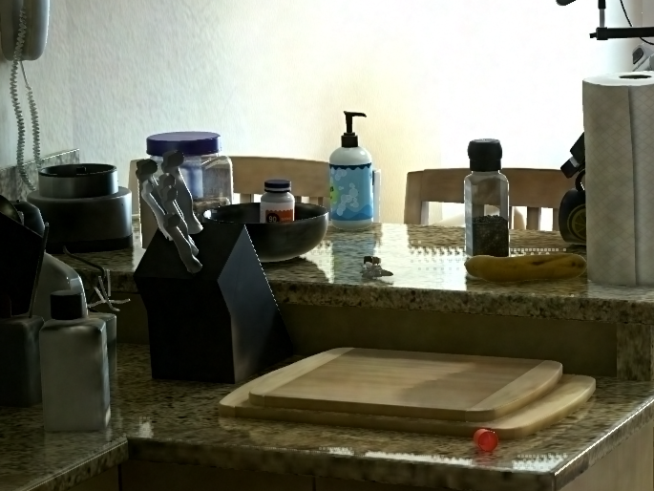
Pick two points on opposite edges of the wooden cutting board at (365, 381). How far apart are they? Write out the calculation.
Actual size ≈ 38.1 cm
Edge pixels: (268, 375), (546, 393)
Size in the image = √((546 − 268)² + (393 − 375)²) = 279 px
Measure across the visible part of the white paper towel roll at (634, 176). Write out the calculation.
Actual size ≈ 30.2 cm
Edge pixels: (632, 71), (638, 286)
Size in the image = √((638 − 632)² + (286 − 71)²) = 215 px
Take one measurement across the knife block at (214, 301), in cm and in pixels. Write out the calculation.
Actual size ≈ 18.1 cm
Edge pixels: (147, 315), (271, 291)
Size in the image = √((271 − 147)² + (315 − 291)²) = 126 px
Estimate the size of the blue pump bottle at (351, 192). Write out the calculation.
Actual size ≈ 12.8 cm
Edge pixels: (350, 148), (352, 229)
Size in the image = √((352 − 350)² + (229 − 148)²) = 81 px
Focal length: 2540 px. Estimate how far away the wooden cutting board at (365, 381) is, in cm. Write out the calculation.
Depth = focal length × actual size ÷ size in the image = 2540 × 38.1 ÷ 279 = 346.9 cm
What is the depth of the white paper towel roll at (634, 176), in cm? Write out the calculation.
Depth = focal length × actual size ÷ size in the image = 2540 × 30.2 ÷ 215 = 356.8 cm
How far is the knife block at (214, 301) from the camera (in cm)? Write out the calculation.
Depth = focal length × actual size ÷ size in the image = 2540 × 18.1 ÷ 126 = 364.9 cm
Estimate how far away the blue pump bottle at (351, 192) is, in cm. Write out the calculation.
Depth = focal length × actual size ÷ size in the image = 2540 × 12.8 ÷ 81 = 401.4 cm
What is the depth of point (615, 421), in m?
3.22
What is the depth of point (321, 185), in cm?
425.7
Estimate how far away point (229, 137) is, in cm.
482.6
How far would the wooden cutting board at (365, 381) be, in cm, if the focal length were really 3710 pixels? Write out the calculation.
Depth = focal length × actual size ÷ size in the image = 3710 × 38.1 ÷ 279 = 506.6 cm
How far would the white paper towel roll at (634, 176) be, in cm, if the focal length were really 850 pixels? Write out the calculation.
Depth = focal length × actual size ÷ size in the image = 850 × 30.2 ÷ 215 = 119.4 cm
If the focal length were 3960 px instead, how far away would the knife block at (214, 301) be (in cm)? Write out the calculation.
Depth = focal length × actual size ÷ size in the image = 3960 × 18.1 ÷ 126 = 568.9 cm
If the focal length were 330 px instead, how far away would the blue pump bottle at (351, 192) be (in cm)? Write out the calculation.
Depth = focal length × actual size ÷ size in the image = 330 × 12.8 ÷ 81 = 52.1 cm
